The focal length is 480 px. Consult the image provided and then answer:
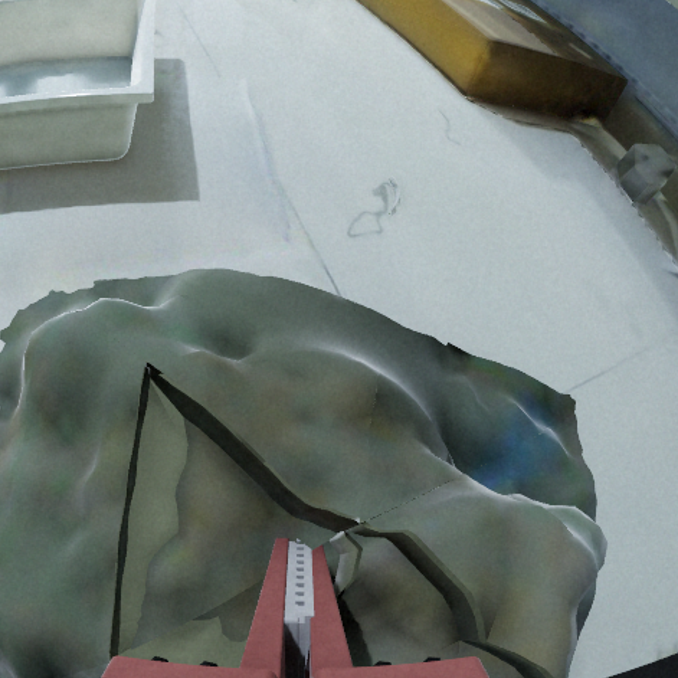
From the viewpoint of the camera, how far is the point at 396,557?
0.328 feet

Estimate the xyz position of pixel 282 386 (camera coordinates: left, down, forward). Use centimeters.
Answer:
(1.6, 1.4, 13.8)

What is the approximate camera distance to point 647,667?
4.8cm

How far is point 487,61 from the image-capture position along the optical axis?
1.978 feet

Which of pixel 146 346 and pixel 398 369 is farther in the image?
pixel 398 369

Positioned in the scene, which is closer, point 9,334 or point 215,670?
point 215,670

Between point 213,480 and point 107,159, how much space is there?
13.87 inches

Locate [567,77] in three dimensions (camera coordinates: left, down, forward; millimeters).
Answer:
(-402, -454, 682)

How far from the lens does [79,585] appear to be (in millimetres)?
107

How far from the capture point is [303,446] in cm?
12.0

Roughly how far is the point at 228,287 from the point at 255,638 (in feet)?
0.447

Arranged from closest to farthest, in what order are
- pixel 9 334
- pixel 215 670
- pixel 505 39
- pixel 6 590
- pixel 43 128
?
pixel 215 670
pixel 6 590
pixel 9 334
pixel 43 128
pixel 505 39

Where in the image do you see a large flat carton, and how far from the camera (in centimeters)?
(431, 12), 64.0 centimeters

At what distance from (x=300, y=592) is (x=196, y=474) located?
1.92 inches

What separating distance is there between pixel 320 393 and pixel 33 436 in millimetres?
108

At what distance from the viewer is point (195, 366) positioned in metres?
0.125

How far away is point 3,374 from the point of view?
0.565 feet

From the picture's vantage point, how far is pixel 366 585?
10.3 cm

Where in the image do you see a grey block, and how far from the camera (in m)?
[647, 173], 0.668 m
